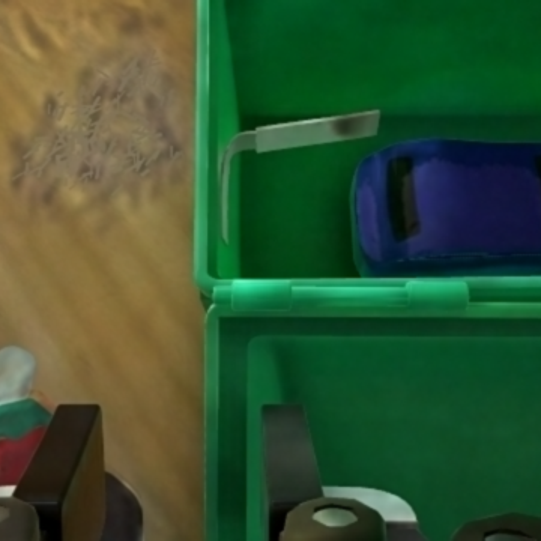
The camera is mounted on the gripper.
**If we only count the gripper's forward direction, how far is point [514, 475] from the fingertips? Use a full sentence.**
The approach depth from the fingertips to point [514, 475] is about 3cm.

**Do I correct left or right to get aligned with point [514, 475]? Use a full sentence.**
For alignment with point [514, 475], the direction of travel is right.

